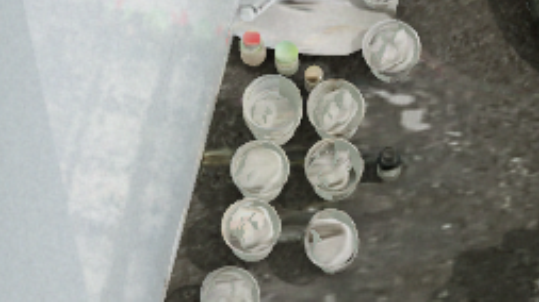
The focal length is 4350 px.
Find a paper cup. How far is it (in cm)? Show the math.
Position in the image: (344, 162)
Edges: (334, 138), (334, 199)
Size in pixels = 199 - 138 = 61 px
Physical size ~ 6.3 cm
Distance from the camera = focal length * physical size / size in pixels = 4350 * 6.3 / 61 = 449.3 cm
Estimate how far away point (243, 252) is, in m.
4.417
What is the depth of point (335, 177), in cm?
439.9
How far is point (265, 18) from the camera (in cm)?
448.8
